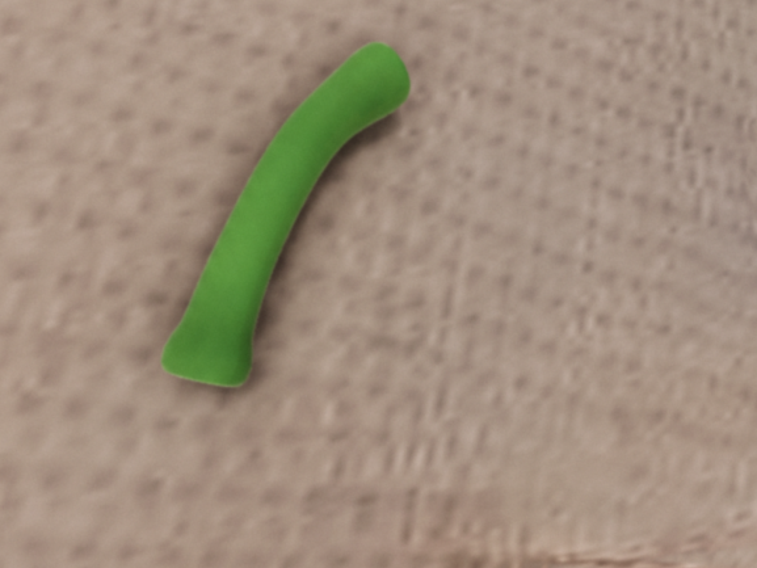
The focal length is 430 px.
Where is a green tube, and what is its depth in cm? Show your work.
Location: (232, 264)
Opposite edges: (190, 379), (382, 43)
Size in the image = √((382 − 190)² + (379 − 43)²) = 387 px
True size ≈ 7.6 cm
Distance from the camera = focal length × true size ÷ size in the image = 430 × 7.6 ÷ 387 = 8.4 cm
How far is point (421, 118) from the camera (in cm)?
10.7
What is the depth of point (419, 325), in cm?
10.0
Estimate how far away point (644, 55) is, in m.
0.128
